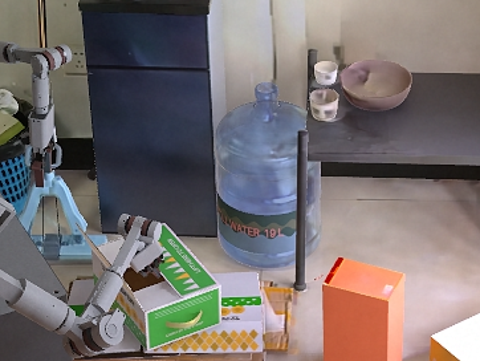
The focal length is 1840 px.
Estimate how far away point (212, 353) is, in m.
4.430
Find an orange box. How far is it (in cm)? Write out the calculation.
Pixel: (363, 313)
Endpoints: (323, 325), (403, 328)
Apparent span = √((403 − 323)² + (328 − 325)²) = 80 px
Actual span ≈ 19.1 cm
Depth = focal length × actual span / apparent span = 1840 × 19.1 / 80 = 439.3 cm
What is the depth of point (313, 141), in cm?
449.0
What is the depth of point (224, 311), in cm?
454.2
